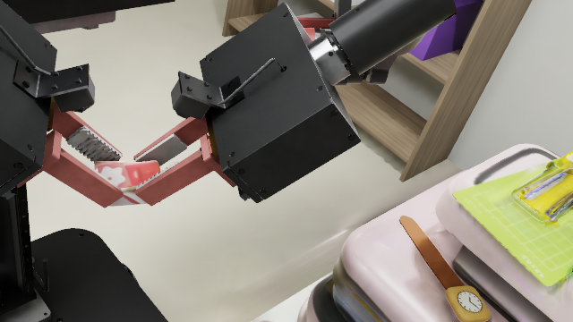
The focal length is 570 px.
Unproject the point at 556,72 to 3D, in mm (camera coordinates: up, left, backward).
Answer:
(322, -986, -2068)

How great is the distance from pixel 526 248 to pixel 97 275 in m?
0.987

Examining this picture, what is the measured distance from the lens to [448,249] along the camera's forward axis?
0.733 metres

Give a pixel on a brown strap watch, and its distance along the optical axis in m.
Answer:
[467,297], 0.652 m

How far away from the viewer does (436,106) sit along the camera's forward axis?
82.29 inches

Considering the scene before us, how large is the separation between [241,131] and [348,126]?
0.243 feet

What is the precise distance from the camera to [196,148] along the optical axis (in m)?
2.182

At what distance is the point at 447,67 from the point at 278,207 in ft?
2.681

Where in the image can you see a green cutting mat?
(525, 232)

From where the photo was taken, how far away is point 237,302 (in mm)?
1684

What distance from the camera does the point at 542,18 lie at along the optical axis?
2048 mm

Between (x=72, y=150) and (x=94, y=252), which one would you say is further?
(x=72, y=150)

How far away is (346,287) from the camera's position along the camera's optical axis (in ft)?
2.321

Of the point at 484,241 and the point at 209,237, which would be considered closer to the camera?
the point at 484,241

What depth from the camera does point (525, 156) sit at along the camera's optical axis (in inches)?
28.92

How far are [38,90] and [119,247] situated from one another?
4.719 feet

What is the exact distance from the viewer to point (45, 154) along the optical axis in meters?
0.369

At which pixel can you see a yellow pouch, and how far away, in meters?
[551, 194], 0.663 meters

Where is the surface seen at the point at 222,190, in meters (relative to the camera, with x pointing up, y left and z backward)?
(-0.105, 0.230, -2.038)

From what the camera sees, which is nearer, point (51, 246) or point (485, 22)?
point (51, 246)
